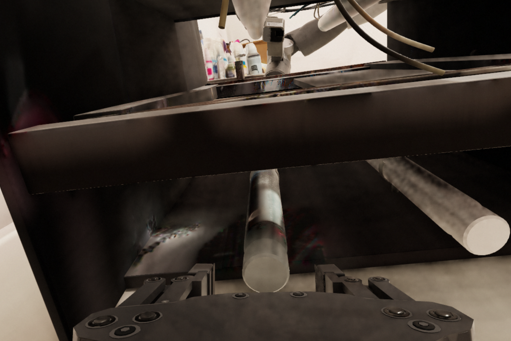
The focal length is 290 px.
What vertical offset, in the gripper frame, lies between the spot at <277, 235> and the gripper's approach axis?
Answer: up 1.7 centimeters
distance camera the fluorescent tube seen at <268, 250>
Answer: 15.1 centimeters
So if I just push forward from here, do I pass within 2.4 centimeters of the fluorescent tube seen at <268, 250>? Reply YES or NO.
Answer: YES
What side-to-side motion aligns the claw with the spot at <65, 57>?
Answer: left 11.1 centimeters
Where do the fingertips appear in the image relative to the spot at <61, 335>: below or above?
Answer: above
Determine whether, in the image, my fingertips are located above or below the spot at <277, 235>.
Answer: below
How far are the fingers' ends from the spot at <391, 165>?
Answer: 16.8 centimeters
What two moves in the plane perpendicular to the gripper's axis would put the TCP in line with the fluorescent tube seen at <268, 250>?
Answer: right 0.2 centimeters, then up 1.2 centimeters
